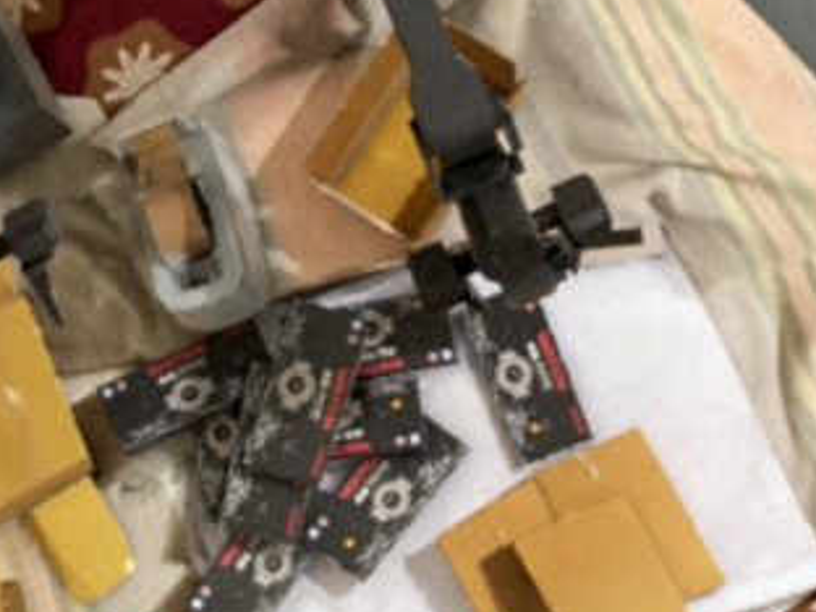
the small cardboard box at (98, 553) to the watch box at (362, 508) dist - 29 cm.
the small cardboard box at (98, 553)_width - 9 cm.
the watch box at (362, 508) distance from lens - 179 cm.
